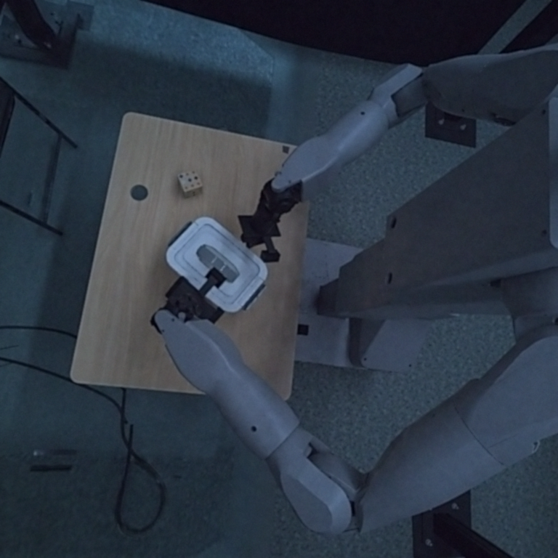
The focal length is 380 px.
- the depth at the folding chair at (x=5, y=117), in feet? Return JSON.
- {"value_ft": 4.1}
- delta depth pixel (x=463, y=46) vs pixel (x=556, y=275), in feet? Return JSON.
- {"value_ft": 4.4}
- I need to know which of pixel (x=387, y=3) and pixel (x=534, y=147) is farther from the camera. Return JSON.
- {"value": "pixel (x=387, y=3)"}
